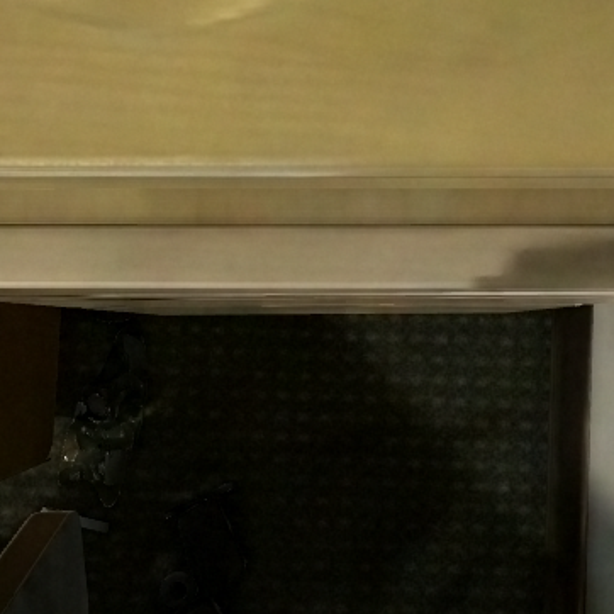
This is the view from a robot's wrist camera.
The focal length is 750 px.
The z-distance from the camera to the spot at (279, 63) is 18.6 centimeters.
The spot at (433, 489) sits 90.6 centimeters from the camera.
The camera is separated from the spot at (523, 129) by 18.3 centimeters.
The depth of the spot at (207, 516) is 89.8 centimeters.
The spot at (452, 350) lies at roughly 91.0 centimeters from the camera.
Measured from the camera, the closer of the spot at (397, 234) and the spot at (295, 526) is the spot at (397, 234).
